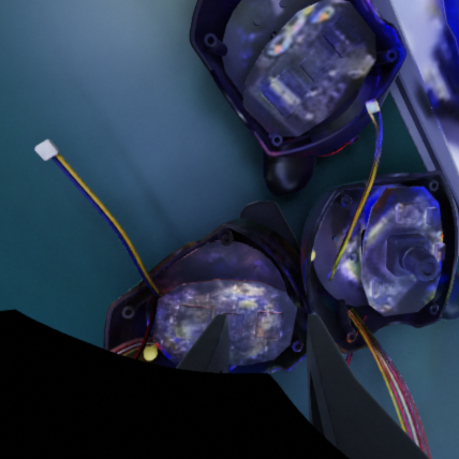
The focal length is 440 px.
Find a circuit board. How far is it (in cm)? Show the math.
Location: (313, 62)
Edge pixels: (256, 121), (361, 16)
Apparent size = √((361 - 256)² + (121 - 16)²) = 148 px
Actual size ≈ 6.4 cm
Depth = focal length × actual size / apparent size = 440 × 6.4 / 148 = 19.0 cm
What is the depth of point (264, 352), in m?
0.206
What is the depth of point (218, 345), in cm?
10.6
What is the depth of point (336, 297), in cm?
22.1
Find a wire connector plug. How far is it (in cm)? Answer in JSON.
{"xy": [49, 147], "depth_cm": 13.2}
